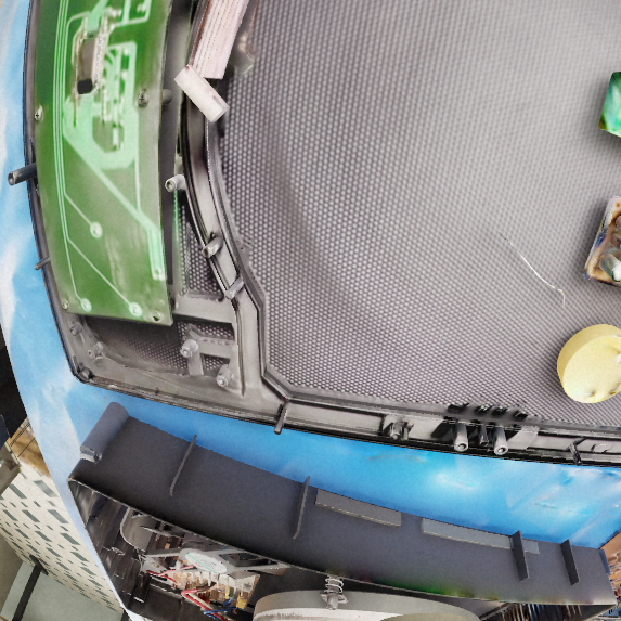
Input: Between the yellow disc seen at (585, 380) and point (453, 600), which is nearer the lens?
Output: The yellow disc seen at (585, 380).
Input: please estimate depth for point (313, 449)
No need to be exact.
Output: 22 centimeters.
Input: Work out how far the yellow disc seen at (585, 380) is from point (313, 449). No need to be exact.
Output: 15 centimeters.
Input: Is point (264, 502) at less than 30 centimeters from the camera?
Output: Yes.
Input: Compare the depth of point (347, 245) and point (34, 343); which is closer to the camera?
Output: Point (347, 245).
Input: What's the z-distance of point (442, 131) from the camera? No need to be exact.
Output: 12 centimeters.
